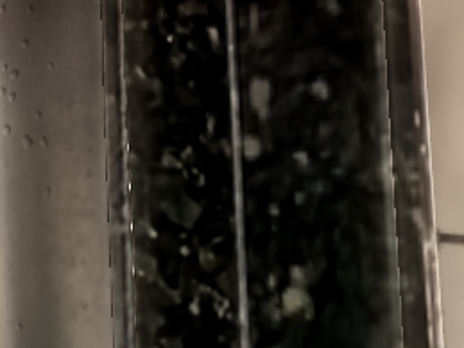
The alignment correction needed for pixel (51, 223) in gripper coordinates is 9.2 cm to the left and 23.2 cm down.
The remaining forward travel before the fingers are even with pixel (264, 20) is 34.2 cm.
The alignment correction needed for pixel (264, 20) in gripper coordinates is 2.9 cm to the right and 11.8 cm down.
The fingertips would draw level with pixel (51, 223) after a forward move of 31.5 cm.
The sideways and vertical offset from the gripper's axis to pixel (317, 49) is 5.3 cm to the right and 11.7 cm down.
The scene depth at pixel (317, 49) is 41.0 cm.
